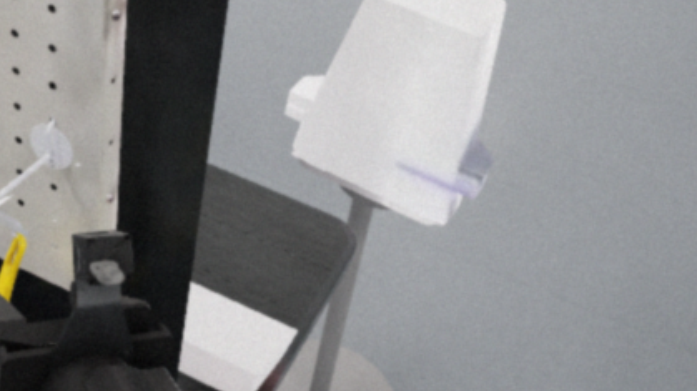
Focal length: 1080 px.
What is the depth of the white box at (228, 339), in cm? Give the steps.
Real span ≈ 8.9 cm
Endpoints: (208, 385), (244, 306)
Span in the image = sqrt((244 - 208)^2 + (385 - 306)^2) = 87 px
Distance = focal length * real span / span in the image = 1080 * 8.9 / 87 = 110.5 cm
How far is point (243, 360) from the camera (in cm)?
106.4
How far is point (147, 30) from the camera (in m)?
0.71
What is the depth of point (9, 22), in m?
0.69
